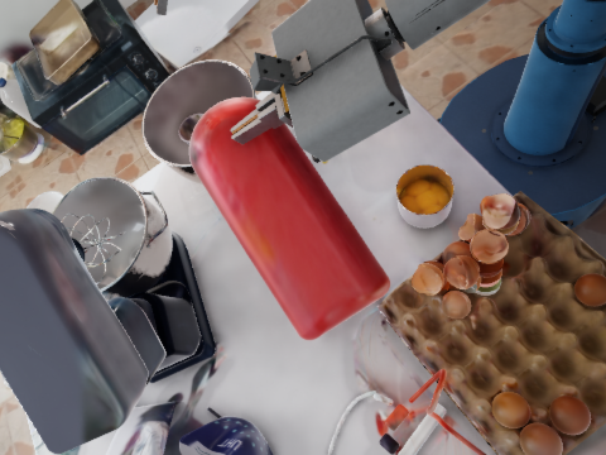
Question: depth from camera for the brown egg at pixel column 600, row 292
Answer: 24 inches

Question: How far from the camera would you say the red stand mixer at pixel column 333, row 277 is?
Answer: 19 inches

Question: camera to the eggshell at pixel column 431, row 279 distance pls
Answer: 27 inches

